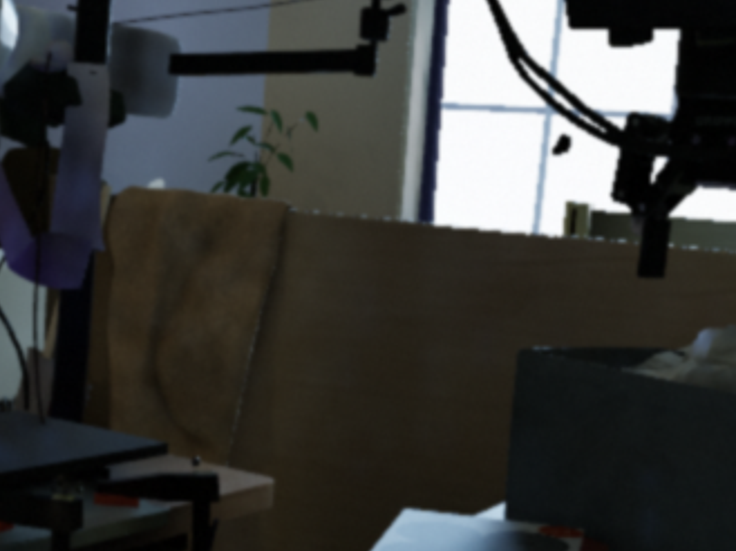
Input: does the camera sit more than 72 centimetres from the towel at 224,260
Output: Yes.
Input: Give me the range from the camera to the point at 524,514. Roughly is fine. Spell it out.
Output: Eighty-five centimetres.
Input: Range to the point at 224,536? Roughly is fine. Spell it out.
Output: One hundred eighty-two centimetres.
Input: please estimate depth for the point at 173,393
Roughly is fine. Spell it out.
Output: One hundred seventy-eight centimetres.
